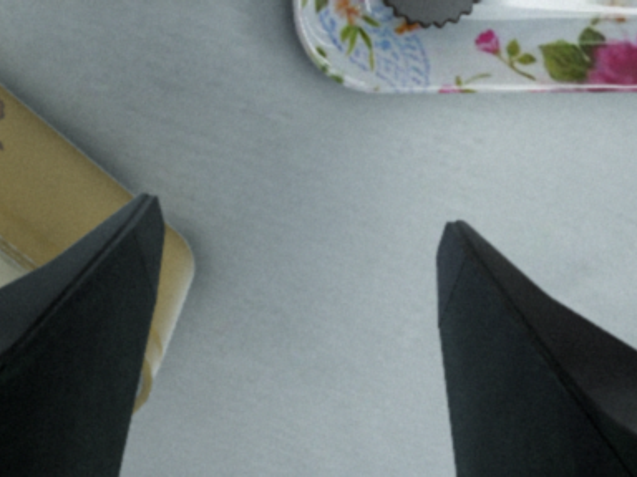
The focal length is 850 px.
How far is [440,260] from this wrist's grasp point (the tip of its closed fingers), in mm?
27

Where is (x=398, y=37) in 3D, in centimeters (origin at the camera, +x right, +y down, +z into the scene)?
(2.2, -5.5, 23.3)

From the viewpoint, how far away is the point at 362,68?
0.23 meters

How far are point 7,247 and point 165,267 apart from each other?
5.6 cm

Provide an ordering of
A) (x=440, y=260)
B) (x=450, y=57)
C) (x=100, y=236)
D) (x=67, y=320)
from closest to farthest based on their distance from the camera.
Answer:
(x=67, y=320), (x=100, y=236), (x=440, y=260), (x=450, y=57)

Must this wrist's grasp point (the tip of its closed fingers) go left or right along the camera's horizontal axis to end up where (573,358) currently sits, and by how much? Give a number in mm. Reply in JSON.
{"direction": "right", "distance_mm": 30}

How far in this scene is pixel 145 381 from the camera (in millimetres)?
219

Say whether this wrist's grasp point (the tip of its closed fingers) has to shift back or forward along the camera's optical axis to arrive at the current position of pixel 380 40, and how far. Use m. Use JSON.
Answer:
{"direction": "forward", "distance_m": 0.093}

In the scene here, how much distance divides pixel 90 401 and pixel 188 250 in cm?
16.1

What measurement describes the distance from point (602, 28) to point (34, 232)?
0.16m

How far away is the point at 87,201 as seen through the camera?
0.24 meters

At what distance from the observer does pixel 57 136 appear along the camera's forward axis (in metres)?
0.25

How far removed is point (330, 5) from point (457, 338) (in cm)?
12.6

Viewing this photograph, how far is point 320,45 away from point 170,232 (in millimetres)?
79

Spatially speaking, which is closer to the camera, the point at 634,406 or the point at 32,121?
the point at 634,406

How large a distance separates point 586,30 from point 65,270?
175 millimetres

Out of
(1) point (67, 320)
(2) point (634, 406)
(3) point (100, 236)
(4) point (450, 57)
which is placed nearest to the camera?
(2) point (634, 406)

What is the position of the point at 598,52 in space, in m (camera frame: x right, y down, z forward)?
(0.075, -0.050, 0.229)

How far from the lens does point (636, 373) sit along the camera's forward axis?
8.4 cm

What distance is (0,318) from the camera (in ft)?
0.29

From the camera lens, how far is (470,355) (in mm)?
120

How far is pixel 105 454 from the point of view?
0.12 m

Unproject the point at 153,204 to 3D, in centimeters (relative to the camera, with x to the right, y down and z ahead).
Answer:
(-2.7, -0.6, 13.9)

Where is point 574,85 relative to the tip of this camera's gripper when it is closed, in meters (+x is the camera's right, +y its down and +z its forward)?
(0.072, -0.034, 0.088)

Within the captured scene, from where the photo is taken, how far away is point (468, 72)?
0.23 meters

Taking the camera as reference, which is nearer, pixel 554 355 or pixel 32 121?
pixel 554 355

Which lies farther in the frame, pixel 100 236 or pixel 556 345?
pixel 100 236
